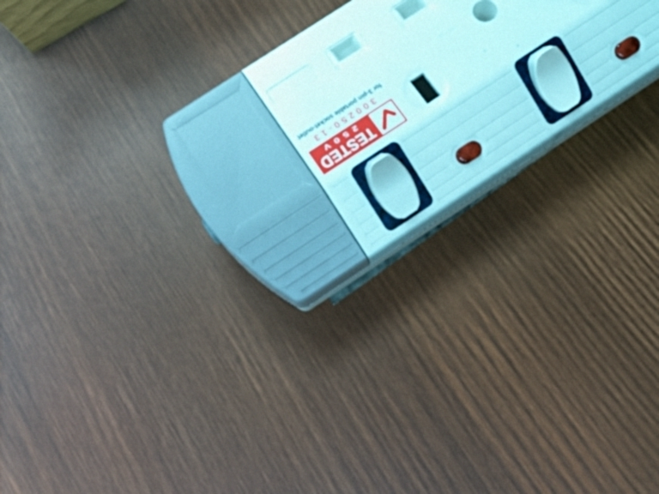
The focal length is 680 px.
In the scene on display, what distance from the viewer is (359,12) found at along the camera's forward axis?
0.195m

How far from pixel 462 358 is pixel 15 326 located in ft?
0.445

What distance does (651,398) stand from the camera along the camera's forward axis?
0.189 m

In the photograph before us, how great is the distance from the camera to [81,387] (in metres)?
0.203

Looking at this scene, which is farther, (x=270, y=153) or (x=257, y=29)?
(x=257, y=29)

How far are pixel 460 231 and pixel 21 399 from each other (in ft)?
0.461

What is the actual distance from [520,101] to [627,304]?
0.215 ft

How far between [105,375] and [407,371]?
8.9cm

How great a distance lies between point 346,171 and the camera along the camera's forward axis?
0.185 m

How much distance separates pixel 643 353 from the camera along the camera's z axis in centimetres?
19.1

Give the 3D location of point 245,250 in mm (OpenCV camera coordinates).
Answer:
(-22, 1, 183)

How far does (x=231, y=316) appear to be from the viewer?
0.671 feet

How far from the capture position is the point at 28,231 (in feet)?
0.711

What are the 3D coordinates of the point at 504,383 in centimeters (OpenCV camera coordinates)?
(5.0, 3.9, 19.3)

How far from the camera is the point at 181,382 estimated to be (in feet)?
0.660

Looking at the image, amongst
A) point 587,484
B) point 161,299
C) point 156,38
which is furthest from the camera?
point 156,38

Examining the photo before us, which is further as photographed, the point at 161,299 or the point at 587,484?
the point at 161,299
